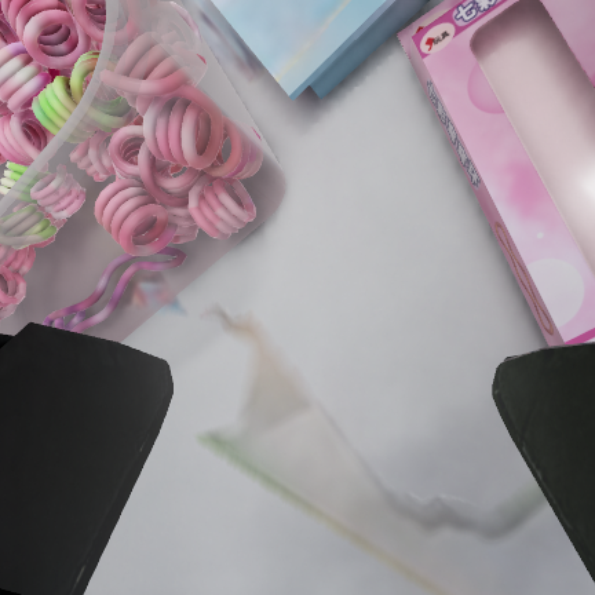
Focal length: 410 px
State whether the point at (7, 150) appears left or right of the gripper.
left
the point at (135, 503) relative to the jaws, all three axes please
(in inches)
5.2 to the left; 8.4 down; 4.0 forward
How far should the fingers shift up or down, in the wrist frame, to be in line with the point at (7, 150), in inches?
0.5 up
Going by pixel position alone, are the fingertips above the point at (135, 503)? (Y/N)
Y
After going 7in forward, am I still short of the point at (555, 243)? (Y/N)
N
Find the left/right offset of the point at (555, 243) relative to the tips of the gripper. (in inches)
4.0 to the right
